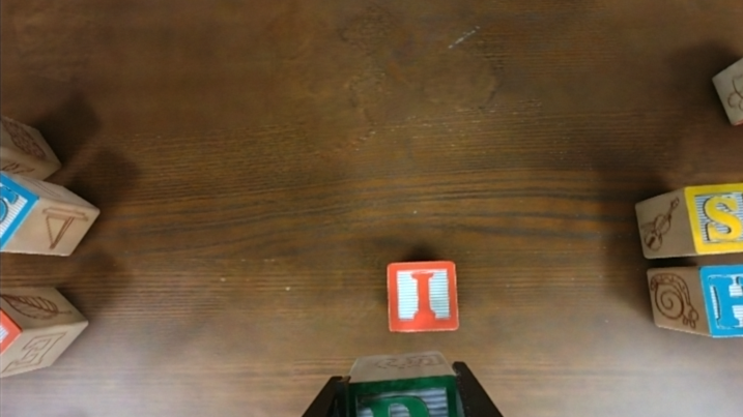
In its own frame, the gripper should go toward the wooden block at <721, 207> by 5.7 inches to the right and 1.6 inches up.
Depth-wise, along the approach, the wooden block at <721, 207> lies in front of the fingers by 2.3 inches.
